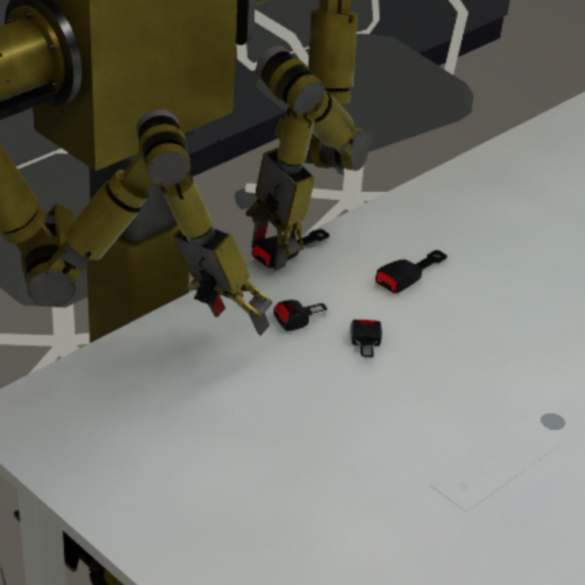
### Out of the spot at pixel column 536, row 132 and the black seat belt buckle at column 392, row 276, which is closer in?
black seat belt buckle at column 392, row 276

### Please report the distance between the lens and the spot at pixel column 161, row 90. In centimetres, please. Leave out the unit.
224

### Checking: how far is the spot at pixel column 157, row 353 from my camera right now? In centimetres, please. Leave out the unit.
227

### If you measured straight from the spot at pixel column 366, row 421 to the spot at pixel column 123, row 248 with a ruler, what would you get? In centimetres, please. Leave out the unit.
55

